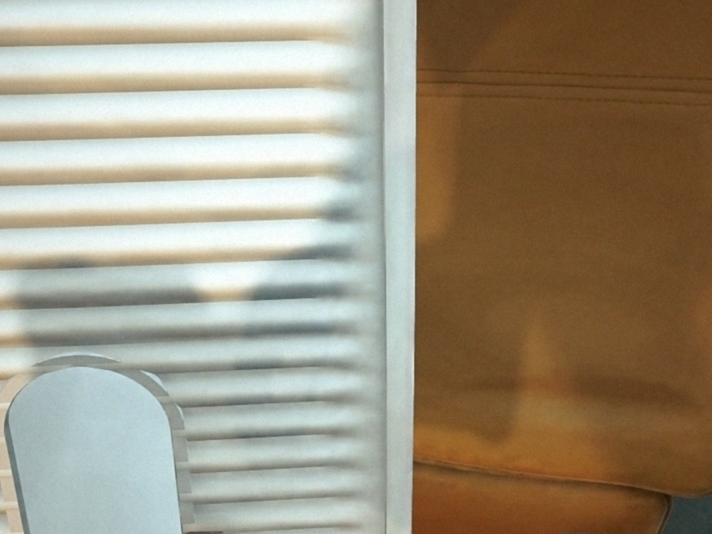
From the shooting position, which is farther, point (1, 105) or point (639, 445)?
point (639, 445)

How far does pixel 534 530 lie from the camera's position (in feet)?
1.94

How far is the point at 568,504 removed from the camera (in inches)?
22.72

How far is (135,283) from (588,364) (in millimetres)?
432

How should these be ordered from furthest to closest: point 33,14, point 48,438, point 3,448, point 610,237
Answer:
point 610,237 > point 48,438 > point 3,448 > point 33,14

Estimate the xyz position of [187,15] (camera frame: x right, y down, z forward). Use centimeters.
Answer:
(-2.1, -3.2, 13.3)

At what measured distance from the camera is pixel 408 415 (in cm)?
16.1

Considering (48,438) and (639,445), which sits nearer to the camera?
(48,438)

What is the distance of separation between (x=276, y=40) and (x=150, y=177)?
26 millimetres

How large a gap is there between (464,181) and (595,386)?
13.1 centimetres

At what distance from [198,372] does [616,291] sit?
16.42 inches

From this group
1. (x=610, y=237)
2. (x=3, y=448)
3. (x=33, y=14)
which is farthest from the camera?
(x=610, y=237)

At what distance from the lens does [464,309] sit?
0.56 m

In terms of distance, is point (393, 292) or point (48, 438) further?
point (48, 438)

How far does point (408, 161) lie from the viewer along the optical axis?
0.468 feet

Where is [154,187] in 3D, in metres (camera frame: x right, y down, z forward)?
(-0.028, -0.011, 0.144)

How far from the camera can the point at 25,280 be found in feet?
0.48

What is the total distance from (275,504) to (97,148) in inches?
2.58

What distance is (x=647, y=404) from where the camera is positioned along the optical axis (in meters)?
0.55

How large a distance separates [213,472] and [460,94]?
38.6 cm

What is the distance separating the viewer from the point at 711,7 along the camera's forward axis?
0.48 metres

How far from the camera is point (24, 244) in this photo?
145 millimetres

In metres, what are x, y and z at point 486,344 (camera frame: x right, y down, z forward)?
(0.070, 0.042, 0.558)
